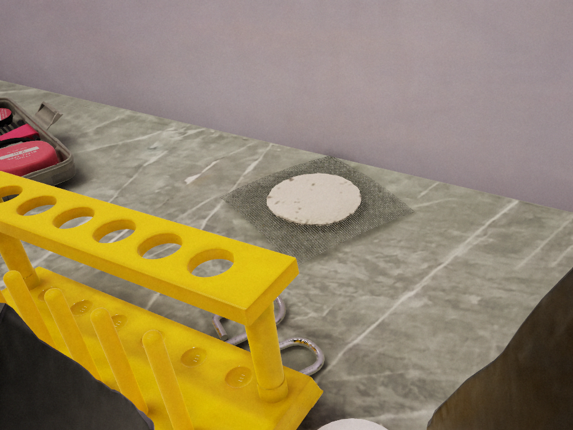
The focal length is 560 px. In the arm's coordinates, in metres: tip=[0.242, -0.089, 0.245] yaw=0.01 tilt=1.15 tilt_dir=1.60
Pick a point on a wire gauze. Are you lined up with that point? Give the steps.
Wire gauze: at (324, 209)
Spot straight below the gripper: below the image
Error right in the image ≈ 0.007 m
Error up in the image ≈ 0.313 m
Image right, in the arm's axes = (cos(yaw), sin(yaw)) = (cos(0.01), sin(0.01)) = (1.000, 0.010)
Image up, in the arm's axes = (-sin(yaw), cos(yaw)) = (-0.010, 1.000)
Move = error right · image right + error up · image up = 0.007 · (1.000, 0.010) + 0.313 · (-0.010, 1.000) = (0.004, 0.313) m
Target = tip + move = (0.242, -0.089) + (0.004, 0.313) = (0.246, 0.224) m
Distance to move = √(0.004² + 0.313²) = 0.313 m
Lined up (within 0.02 m)? 0.313 ≥ 0.02, so no
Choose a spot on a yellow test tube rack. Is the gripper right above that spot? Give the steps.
Yellow test tube rack: at (165, 379)
Spot straight below the gripper: below the image
Error right in the image ≈ -0.063 m
Error up in the image ≈ 0.092 m
Image right, in the arm's axes = (cos(yaw), sin(yaw)) = (cos(0.01), sin(0.01)) = (1.000, 0.010)
Image up, in the arm's axes = (-sin(yaw), cos(yaw)) = (-0.010, 1.000)
Move = error right · image right + error up · image up = -0.063 · (1.000, 0.010) + 0.092 · (-0.010, 1.000) = (-0.064, 0.091) m
Target = tip + move = (0.242, -0.089) + (-0.064, 0.091) = (0.178, 0.002) m
Distance to move = √((-0.064)² + 0.091²) = 0.111 m
Lined up (within 0.02 m)? 0.111 ≥ 0.02, so no
